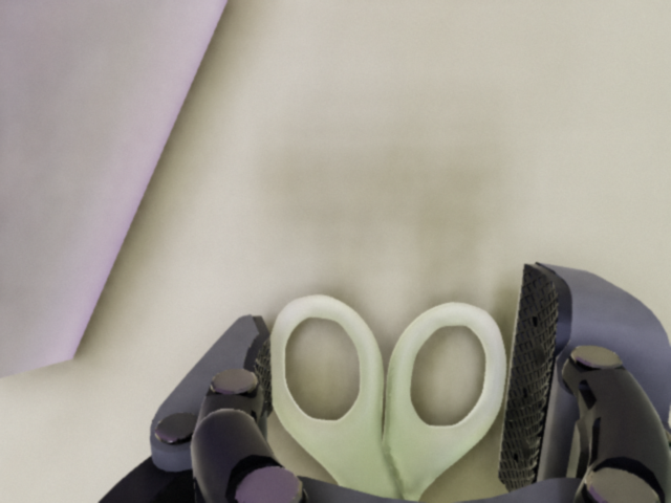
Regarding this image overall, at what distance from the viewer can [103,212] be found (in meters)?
0.144

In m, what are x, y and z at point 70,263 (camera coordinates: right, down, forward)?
(-0.065, 0.003, 0.138)

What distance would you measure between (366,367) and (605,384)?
6.7 centimetres

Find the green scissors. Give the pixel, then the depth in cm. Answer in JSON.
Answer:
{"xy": [404, 462], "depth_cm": 14.2}

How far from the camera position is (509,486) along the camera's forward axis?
0.139m

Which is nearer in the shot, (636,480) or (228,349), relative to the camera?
(636,480)

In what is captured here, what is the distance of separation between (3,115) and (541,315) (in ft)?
0.358

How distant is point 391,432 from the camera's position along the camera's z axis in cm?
14.3

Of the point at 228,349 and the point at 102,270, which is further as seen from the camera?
the point at 102,270

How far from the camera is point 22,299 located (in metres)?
0.123

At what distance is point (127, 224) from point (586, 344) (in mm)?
124

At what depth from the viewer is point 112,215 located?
5.92 inches

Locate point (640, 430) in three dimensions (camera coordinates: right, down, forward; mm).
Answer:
(41, 24, 75)

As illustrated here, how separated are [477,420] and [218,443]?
0.296ft

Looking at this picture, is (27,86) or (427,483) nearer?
(27,86)

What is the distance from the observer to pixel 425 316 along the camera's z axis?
0.480 feet

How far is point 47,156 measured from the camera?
111 millimetres

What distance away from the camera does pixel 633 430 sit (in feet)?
0.247
